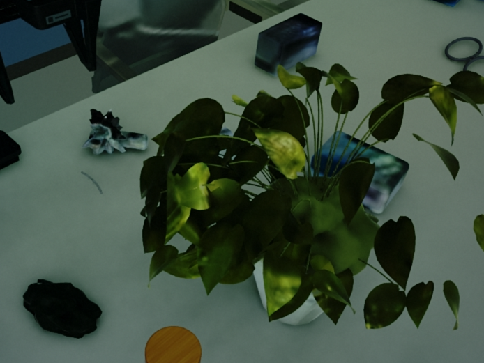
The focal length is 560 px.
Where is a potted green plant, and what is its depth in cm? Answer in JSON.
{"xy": [316, 218], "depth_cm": 63.3}
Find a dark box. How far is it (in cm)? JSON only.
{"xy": [303, 35], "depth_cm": 120.2}
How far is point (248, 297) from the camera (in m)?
0.791
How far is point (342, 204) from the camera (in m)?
0.612
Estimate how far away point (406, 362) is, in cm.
73.4
